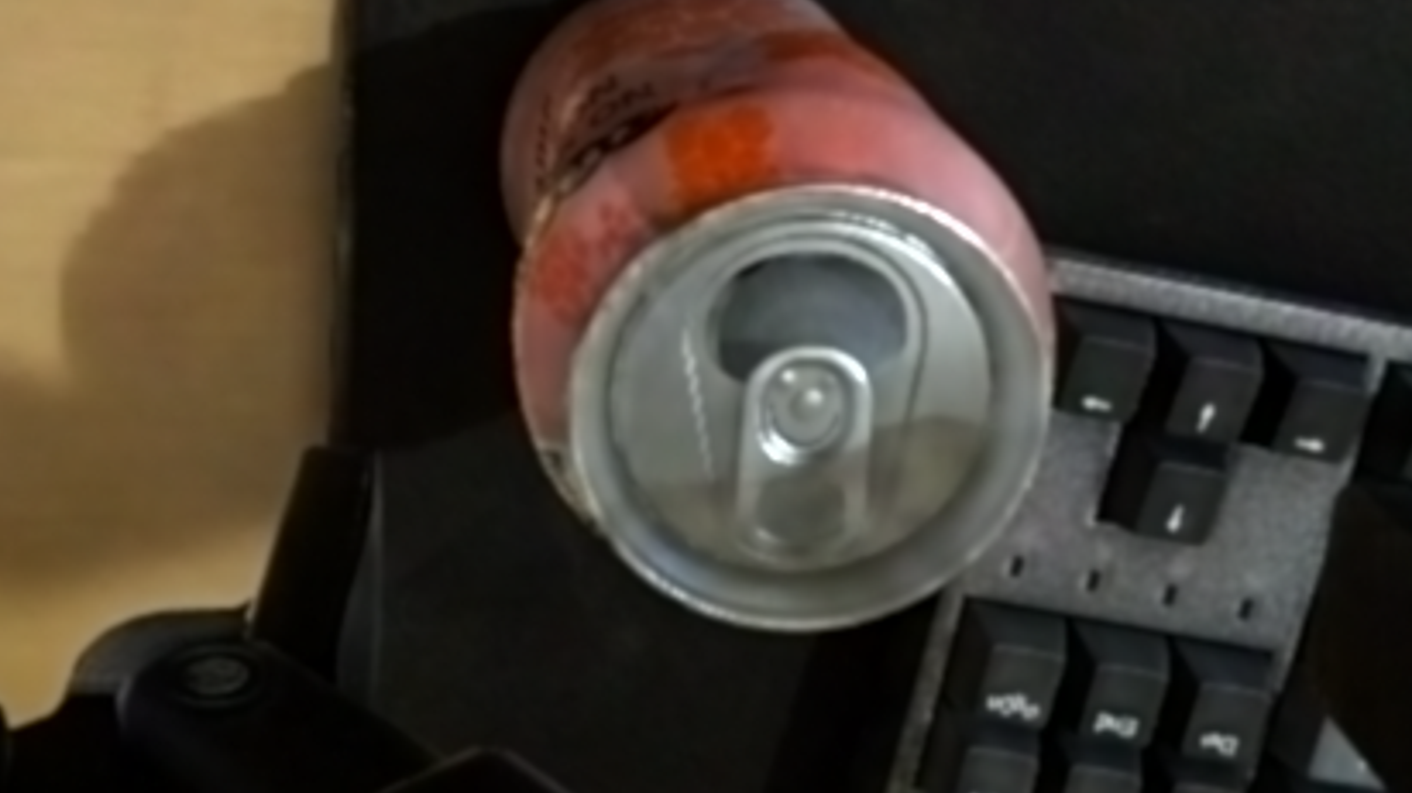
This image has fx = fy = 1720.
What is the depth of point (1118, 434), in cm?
30.9
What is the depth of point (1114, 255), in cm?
31.2
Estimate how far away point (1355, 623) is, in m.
0.15
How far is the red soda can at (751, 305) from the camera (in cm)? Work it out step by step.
True size ≈ 6.2 cm
Opposite edges: (563, 494), (937, 120)
Size in pixels = √((937 − 563)² + (494 − 120)²) = 529 px
Distance = focal length × true size ÷ size in pixels = 1720 × 6.2 ÷ 529 = 20.2 cm
